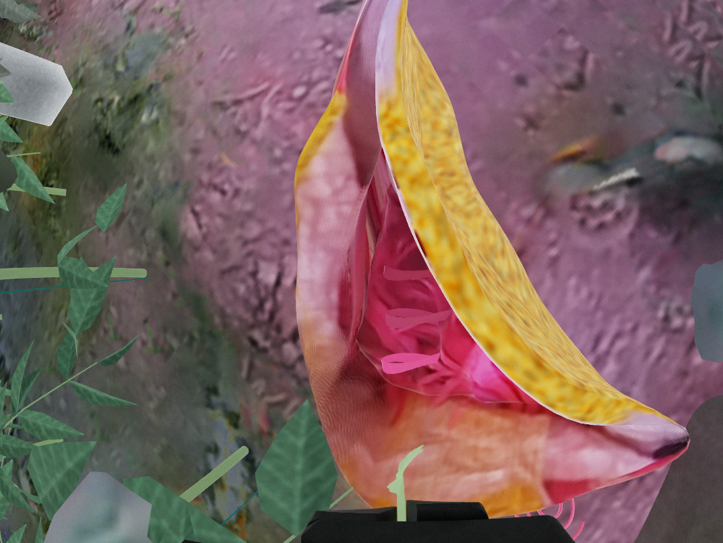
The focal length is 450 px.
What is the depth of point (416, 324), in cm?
39.4
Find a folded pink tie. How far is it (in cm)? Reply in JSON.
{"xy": [400, 322], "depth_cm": 38.3}
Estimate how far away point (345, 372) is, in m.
0.410
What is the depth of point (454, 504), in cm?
11.5
